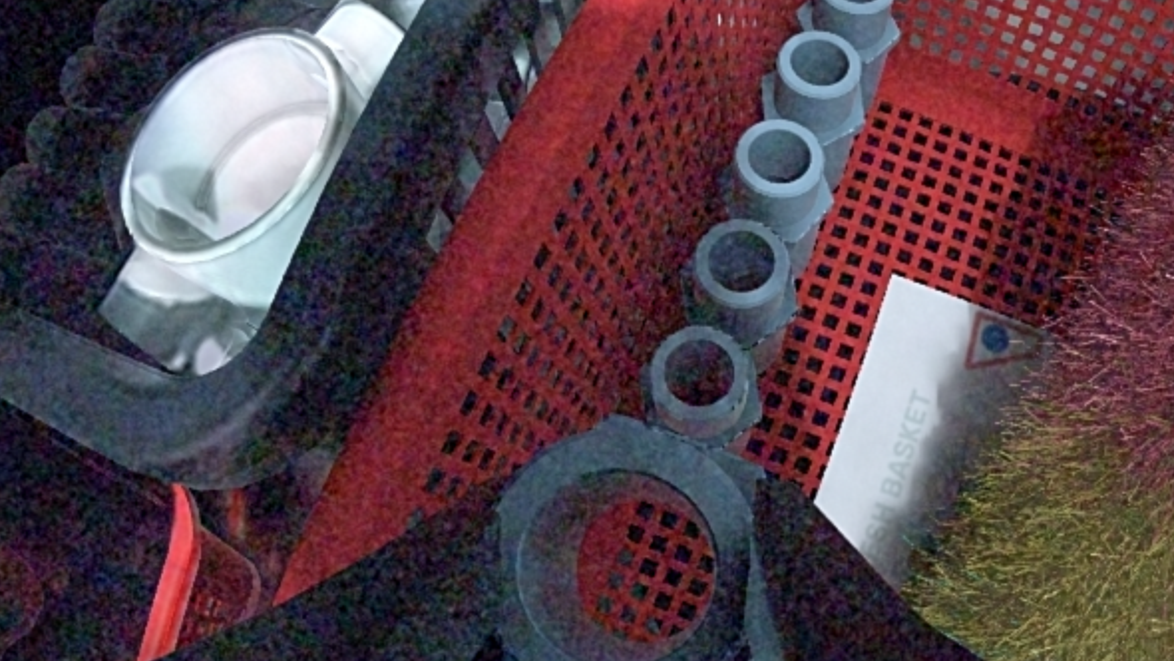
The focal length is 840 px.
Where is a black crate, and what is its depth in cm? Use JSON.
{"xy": [349, 273], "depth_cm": 12.6}
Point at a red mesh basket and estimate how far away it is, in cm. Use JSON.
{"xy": [906, 446], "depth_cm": 26.0}
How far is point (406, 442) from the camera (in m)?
0.141
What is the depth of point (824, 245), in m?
0.283
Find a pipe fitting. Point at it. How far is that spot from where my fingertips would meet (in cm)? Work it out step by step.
Where the fingertips would meet: at (632, 534), depth ≈ 8.4 cm
Pipe fitting: at (536, 536), depth ≈ 7.4 cm
Forward = object depth − fingertip depth = 7.4 − 8.4 = -1.0 cm
Right of the fingertips ≈ -0.8 cm
Down from the fingertips ≈ -0.2 cm
Total distance = √(forward² + right² + down²) = √((-1.0)² + (-0.8)² + (-0.2)²) = 1.3 cm
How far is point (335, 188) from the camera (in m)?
0.131
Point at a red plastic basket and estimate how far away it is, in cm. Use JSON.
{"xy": [237, 594], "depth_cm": 32.0}
